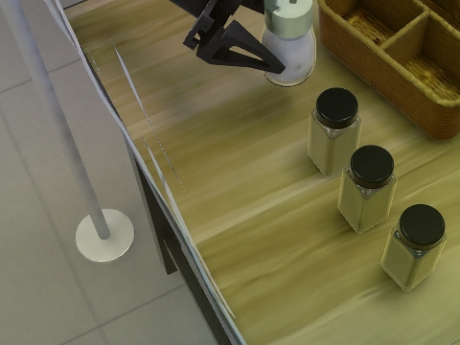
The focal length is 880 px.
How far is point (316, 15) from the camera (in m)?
1.068
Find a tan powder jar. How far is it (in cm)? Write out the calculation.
Pixel: (372, 203)
Edge pixels: (339, 196), (390, 205)
Span in the image = √((390 − 339)² + (205 − 196)²) = 52 px
Real span ≈ 5.4 cm
Distance = focal length × real span ÷ span in the image = 880 × 5.4 ÷ 52 = 91.4 cm
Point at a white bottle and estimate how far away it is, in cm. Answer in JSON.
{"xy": [290, 49], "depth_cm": 88.2}
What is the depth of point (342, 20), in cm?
96.1
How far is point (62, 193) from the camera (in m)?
1.804
